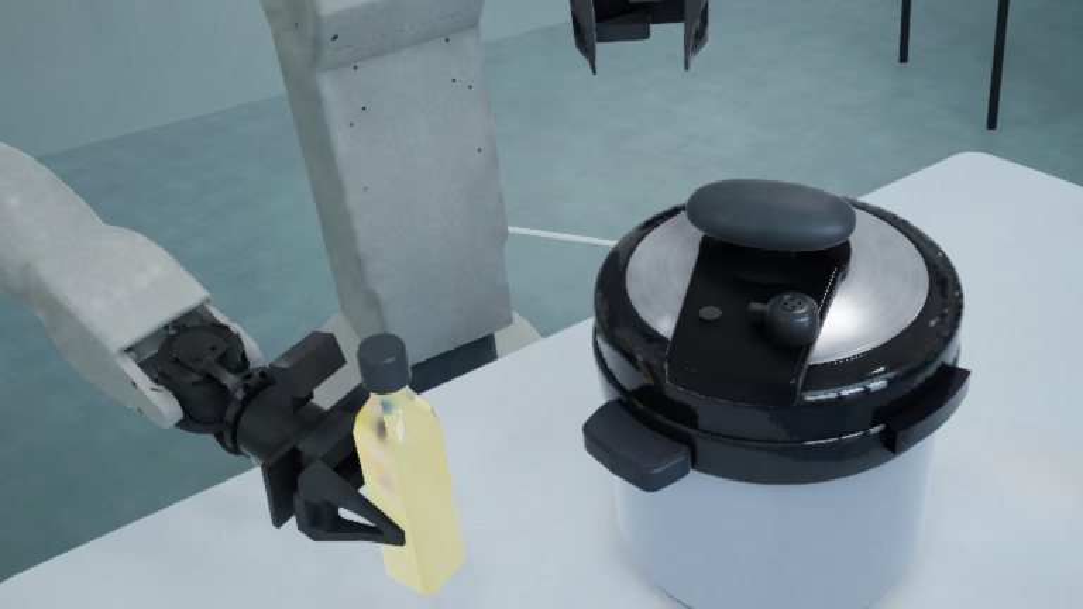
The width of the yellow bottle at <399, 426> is 0.054m.
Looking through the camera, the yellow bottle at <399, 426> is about 0.700m away.
